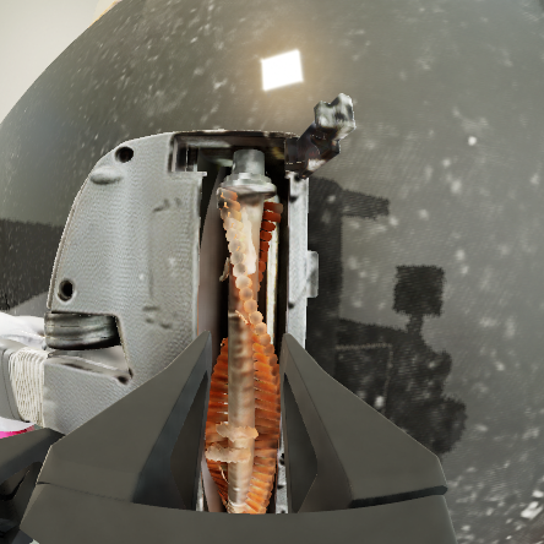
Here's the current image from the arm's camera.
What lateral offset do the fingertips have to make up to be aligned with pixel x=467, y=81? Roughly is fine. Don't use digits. Right four inches
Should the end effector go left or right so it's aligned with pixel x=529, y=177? Right
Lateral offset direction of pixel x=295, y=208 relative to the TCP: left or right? Right
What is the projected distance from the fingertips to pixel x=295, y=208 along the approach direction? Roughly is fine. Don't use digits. One inch
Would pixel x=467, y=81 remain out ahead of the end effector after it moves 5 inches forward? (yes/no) No
